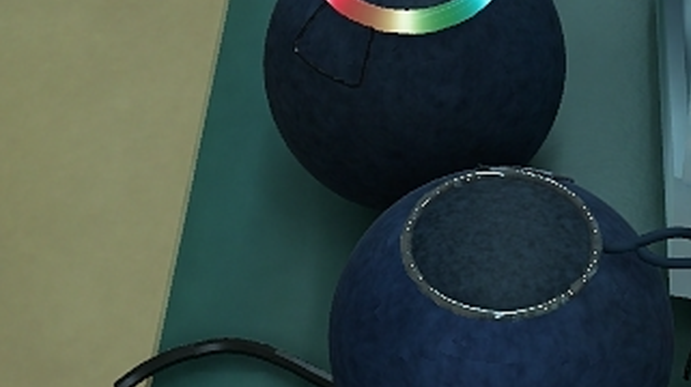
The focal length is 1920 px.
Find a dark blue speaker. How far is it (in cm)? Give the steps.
Position in the image: (429, 91)
Opposite edges: (262, 60), (563, 38)
Span in the image = sqrt((563 - 262)^2 + (60 - 38)^2) = 302 px
Real span ≈ 12.6 cm
Distance from the camera = focal length * real span / span in the image = 1920 * 12.6 / 302 = 80.1 cm
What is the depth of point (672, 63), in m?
0.776
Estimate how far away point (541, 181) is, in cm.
70.8
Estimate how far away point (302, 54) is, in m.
0.791
